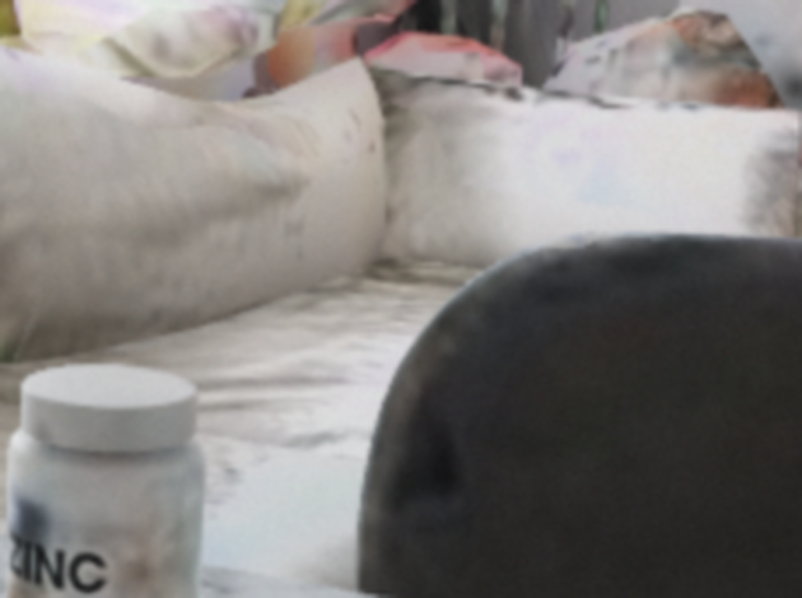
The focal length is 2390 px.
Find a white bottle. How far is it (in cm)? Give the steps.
Pixel: (103, 438)
Endpoints: (7, 545), (202, 549)
Size in the image = sqrt((202 - 7)^2 + (549 - 545)^2) = 195 px
True size: about 5.3 cm
Depth = focal length * true size / size in the image = 2390 * 5.3 / 195 = 65.0 cm
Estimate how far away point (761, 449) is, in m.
1.227
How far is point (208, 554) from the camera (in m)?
1.936
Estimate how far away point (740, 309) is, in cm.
121.0
